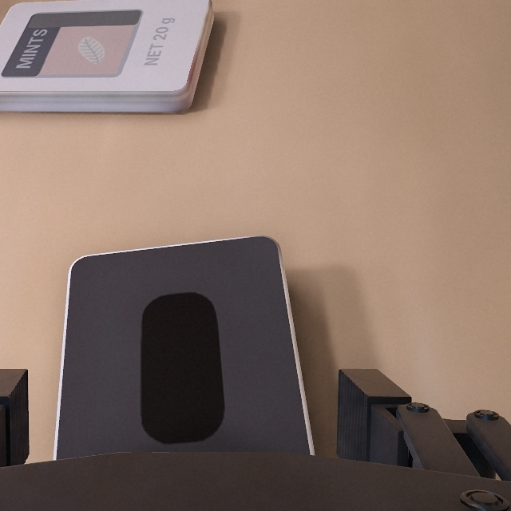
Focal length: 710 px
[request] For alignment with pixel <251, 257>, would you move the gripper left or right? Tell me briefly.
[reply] Pixel <251, 257>? right.
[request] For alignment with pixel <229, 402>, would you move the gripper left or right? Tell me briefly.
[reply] Pixel <229, 402>? right.
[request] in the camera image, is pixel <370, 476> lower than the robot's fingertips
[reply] Yes.
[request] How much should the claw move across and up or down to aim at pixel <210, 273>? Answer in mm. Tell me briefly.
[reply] Needs 9 mm right and 23 mm up to point at pixel <210, 273>.
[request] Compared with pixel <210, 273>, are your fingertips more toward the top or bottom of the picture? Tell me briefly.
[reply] The fingertips are closer to the bottom edge than pixel <210, 273>.
